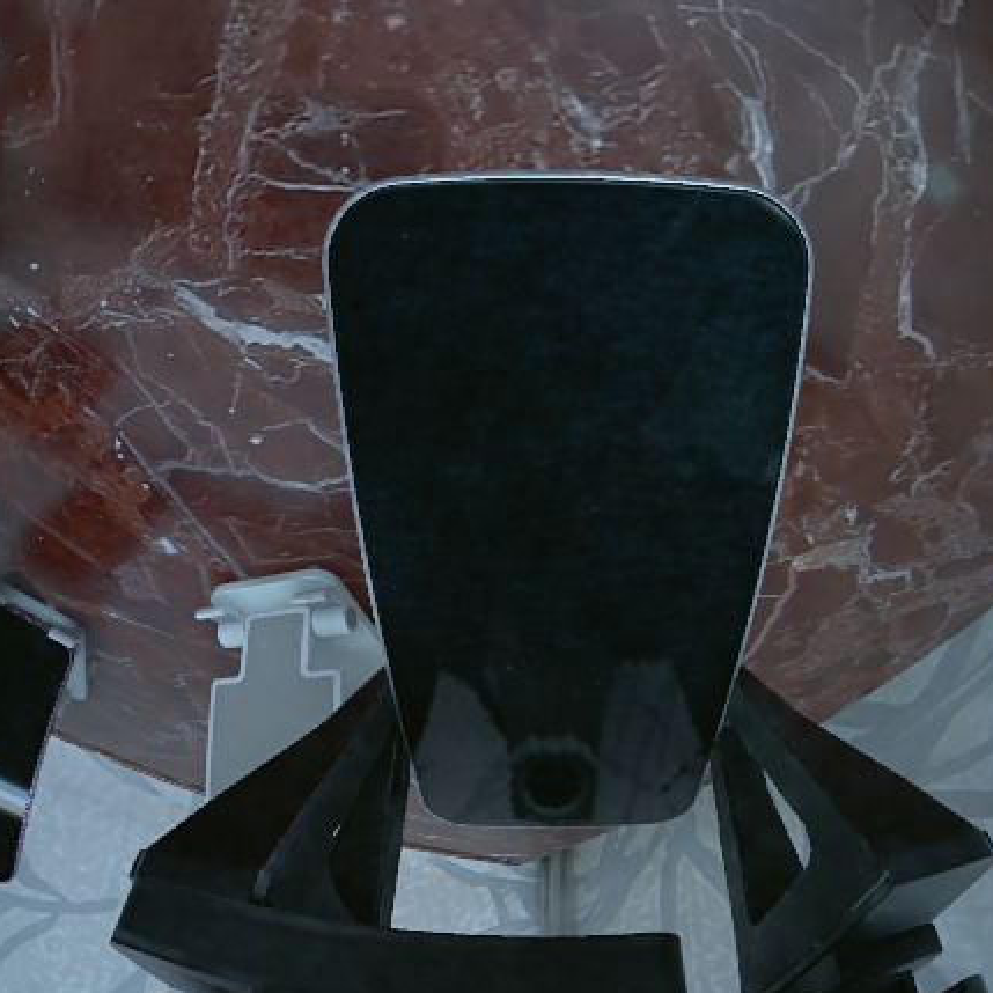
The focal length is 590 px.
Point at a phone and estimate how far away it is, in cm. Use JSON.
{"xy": [554, 378], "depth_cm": 8.3}
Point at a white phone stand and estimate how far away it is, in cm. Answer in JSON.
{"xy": [72, 640], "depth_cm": 23.0}
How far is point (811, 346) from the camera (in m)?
0.157
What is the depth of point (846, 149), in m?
0.116
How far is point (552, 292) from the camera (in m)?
0.077
